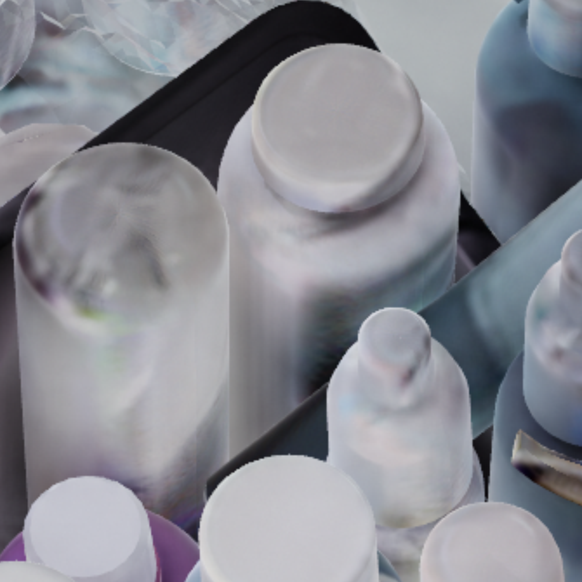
what is distance of the surface at x=478, y=336 to the camera
around 41.4 in
What's the z-distance of the surface at x=494, y=204 from the camera?
around 46.8 in
How far away from the viewer does the surface at x=438, y=223 sit?
around 41.5 in
How far does the camera sit from the surface at x=560, y=240?
around 41.4 in
Please give distance of the surface at x=452, y=496 from the surface at x=478, y=336.
around 2.1 in
What's the camera's distance to the surface at x=452, y=496?
around 39.9 in
